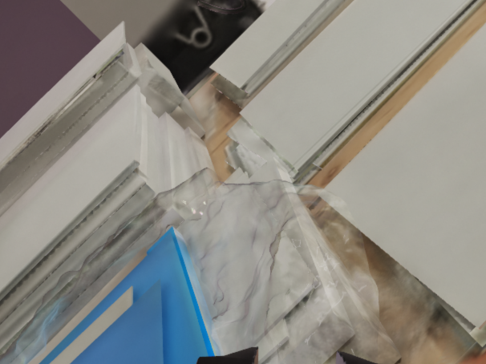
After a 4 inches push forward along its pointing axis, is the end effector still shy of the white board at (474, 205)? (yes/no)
yes
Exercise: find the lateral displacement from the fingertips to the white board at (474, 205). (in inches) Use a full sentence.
The TCP must translate sideways to align with the white board at (474, 205), by 3.7 inches to the right.
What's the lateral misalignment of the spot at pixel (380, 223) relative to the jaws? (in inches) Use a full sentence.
Laterally, the spot at pixel (380, 223) lies away from the gripper tips by 2.1 inches to the right.
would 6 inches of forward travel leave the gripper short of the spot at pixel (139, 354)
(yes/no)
yes
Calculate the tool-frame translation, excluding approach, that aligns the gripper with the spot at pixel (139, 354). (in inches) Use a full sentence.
Aligning the claw with the spot at pixel (139, 354) in the gripper frame takes 3.2 inches to the left and 2.7 inches down.
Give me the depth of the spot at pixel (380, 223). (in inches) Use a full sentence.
As far as I can tell, the spot at pixel (380, 223) is 20.3 inches from the camera.
